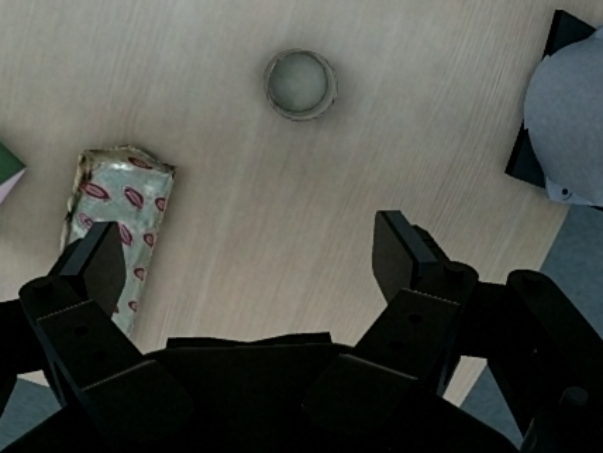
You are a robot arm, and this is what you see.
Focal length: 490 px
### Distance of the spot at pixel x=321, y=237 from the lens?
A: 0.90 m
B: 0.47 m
B

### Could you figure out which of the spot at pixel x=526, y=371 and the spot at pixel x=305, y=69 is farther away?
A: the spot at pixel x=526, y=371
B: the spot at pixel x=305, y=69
B

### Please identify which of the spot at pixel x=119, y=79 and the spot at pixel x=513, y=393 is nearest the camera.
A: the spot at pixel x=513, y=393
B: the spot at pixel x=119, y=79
A

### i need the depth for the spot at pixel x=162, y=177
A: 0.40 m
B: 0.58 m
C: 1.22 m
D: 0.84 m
A

